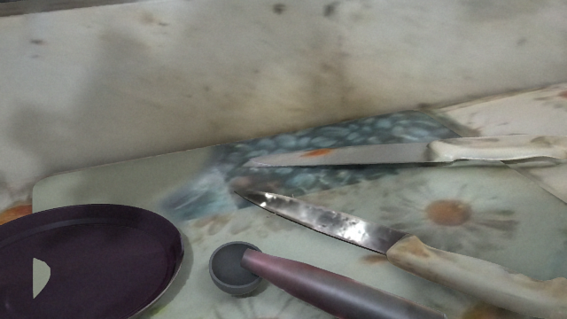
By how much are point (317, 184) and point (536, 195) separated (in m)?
0.20

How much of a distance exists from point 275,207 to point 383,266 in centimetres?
10.7

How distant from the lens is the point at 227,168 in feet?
1.66

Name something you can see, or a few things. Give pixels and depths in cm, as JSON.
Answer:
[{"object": "ice cream scoop", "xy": [236, 272], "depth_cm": 38.6}, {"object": "large knife", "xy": [534, 301], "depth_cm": 34.6}]

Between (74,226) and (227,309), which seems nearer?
(227,309)

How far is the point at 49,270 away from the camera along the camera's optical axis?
1.293 ft

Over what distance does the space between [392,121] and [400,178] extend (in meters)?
0.11

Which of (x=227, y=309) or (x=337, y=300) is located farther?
(x=227, y=309)

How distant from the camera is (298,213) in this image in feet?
1.44

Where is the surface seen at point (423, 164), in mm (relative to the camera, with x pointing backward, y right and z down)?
(-510, 140, 5)

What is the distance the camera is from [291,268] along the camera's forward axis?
347 mm

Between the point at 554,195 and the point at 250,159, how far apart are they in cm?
28.9

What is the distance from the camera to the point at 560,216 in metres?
0.44

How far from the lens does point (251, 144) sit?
54.2 centimetres

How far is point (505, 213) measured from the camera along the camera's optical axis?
446 millimetres

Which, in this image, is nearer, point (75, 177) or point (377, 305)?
point (377, 305)

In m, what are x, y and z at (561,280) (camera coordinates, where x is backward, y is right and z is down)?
(-0.359, 0.196, 0.085)

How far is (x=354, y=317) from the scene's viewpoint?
331 millimetres
